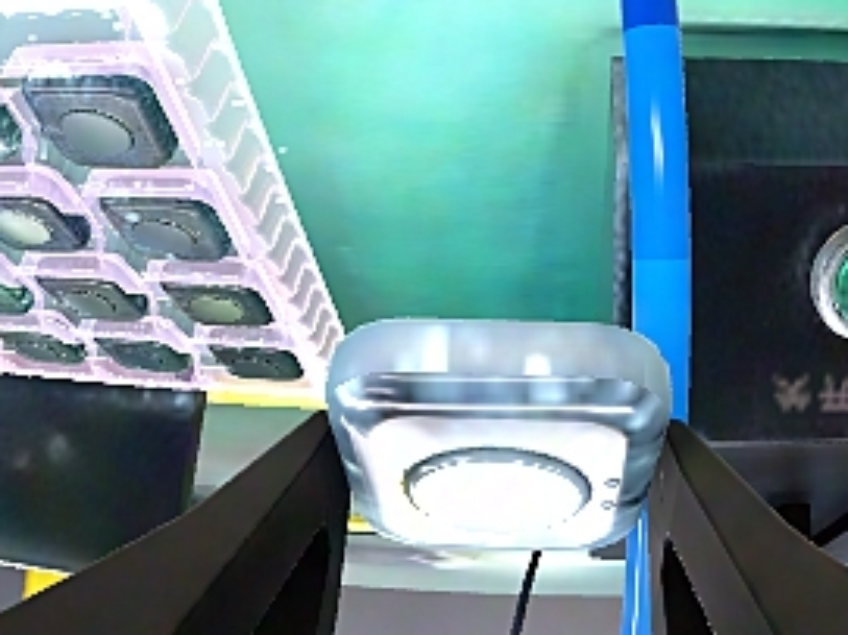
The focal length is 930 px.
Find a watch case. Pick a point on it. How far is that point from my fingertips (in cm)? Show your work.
Where the fingertips would meet: pixel (499, 453), depth ≈ 11.4 cm
Watch case: pixel (511, 398), depth ≈ 9.4 cm
Ahead = object depth - fingertip depth = 9.4 - 11.4 = -2.0 cm
Right of the fingertips ≈ 0.1 cm
Down from the fingertips ≈ -1.0 cm
Straight-line distance = √(ahead² + right² + down²) = √((-2.0)² + 0.1² + (-1.0)²) = 2.2 cm
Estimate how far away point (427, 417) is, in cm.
9.6
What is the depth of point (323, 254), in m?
0.330
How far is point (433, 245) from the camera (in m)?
0.320
